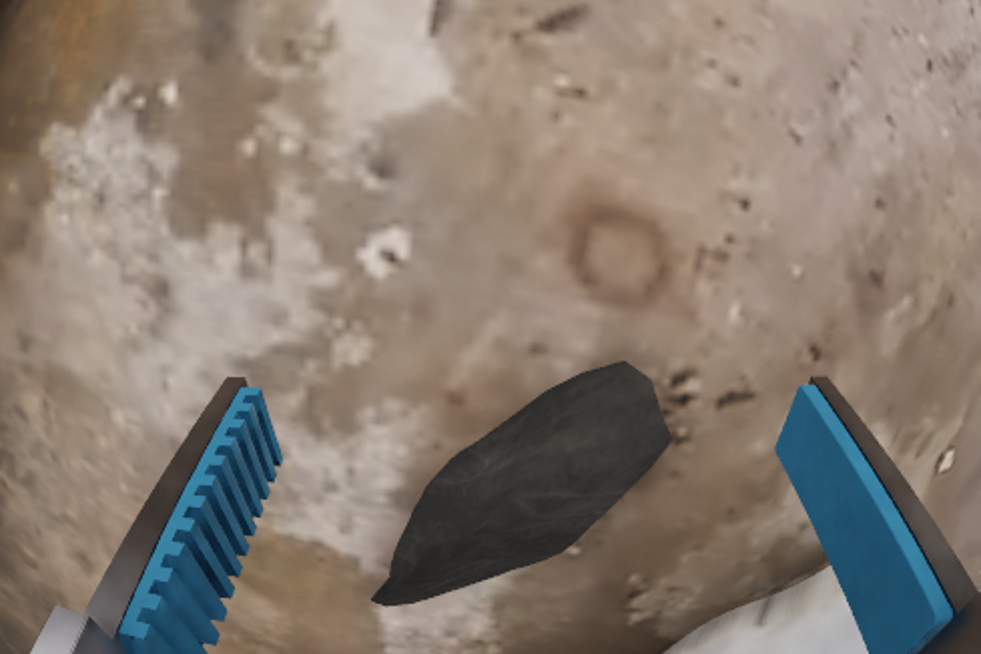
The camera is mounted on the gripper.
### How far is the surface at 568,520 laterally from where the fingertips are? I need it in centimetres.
Centering the tool tip on the surface at 568,520 calls for a sideways translation of 1.2 cm to the right.

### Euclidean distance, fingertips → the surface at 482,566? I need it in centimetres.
From the fingertips, the distance to the surface at 482,566 comes to 7.2 cm.

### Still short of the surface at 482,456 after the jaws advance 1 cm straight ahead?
Yes.

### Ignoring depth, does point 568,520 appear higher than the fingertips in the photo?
No.

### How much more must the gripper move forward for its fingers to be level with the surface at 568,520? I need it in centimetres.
The approach-axis offset between the TCP and the surface at 568,520 is 2.1 cm.

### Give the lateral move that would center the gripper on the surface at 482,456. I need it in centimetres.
Centering the tool tip on the surface at 482,456 calls for a sideways translation of 1.0 cm to the left.

